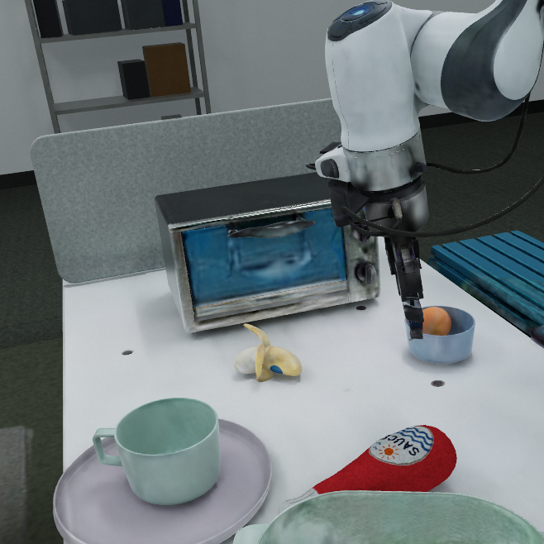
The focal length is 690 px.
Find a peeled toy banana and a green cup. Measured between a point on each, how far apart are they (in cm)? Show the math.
Peeled toy banana: at (275, 362), depth: about 108.2 cm
Green cup: at (181, 430), depth: about 91.5 cm
Gap across the image: about 15.1 cm
Depth gap = 108.2 - 91.5 = 16.7 cm
Distance = sqrt(gap across the image^2 + depth gap^2) = sqrt(15.1^2 + 16.7^2) = 22.5 cm
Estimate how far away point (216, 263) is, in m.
1.196
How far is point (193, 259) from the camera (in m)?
1.183
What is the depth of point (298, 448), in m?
0.926
